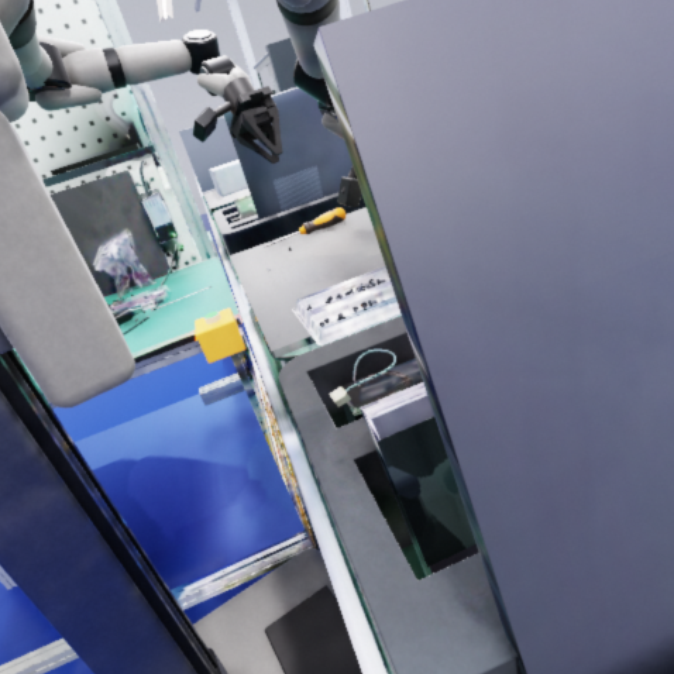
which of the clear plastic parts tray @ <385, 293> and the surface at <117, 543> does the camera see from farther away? It would be the surface at <117, 543>.
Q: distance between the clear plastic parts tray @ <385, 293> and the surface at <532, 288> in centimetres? Roughly 35.2 cm in a straight line.
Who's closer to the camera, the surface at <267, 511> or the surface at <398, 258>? Closer: the surface at <398, 258>
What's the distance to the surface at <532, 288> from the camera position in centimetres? Estimated at 17.4 cm.
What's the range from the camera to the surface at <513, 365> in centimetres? It's roughly 17.7 cm from the lens.
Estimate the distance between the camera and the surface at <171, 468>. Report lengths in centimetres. 184.2 cm from the camera.
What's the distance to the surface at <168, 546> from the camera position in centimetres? Its depth is about 149.1 cm.
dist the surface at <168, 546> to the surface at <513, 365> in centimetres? It comes to 157.6 cm.
